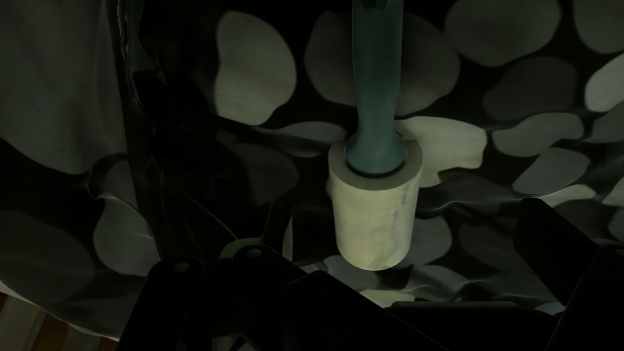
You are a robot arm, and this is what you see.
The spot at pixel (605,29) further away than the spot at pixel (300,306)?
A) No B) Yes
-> B
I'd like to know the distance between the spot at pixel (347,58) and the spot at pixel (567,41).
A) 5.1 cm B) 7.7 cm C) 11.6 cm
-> C
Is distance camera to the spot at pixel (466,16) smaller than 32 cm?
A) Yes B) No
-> A
